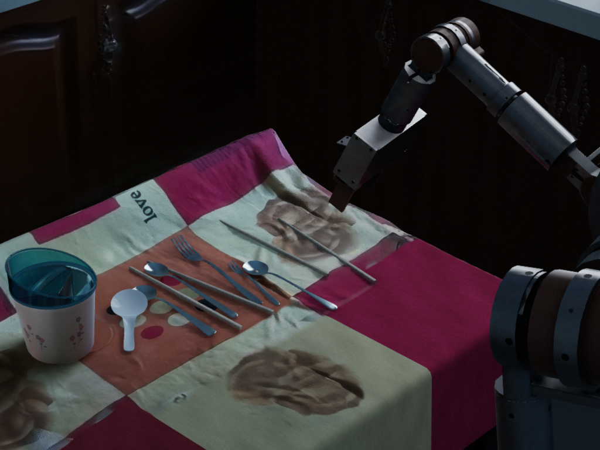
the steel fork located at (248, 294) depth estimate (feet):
8.4
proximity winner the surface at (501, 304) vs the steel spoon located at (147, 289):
surface at (501, 304)
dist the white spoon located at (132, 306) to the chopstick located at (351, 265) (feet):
1.2
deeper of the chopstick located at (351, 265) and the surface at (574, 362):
chopstick located at (351, 265)
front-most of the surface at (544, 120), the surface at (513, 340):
surface at (513, 340)
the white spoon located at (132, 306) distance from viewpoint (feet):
8.3
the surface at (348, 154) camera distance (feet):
7.8
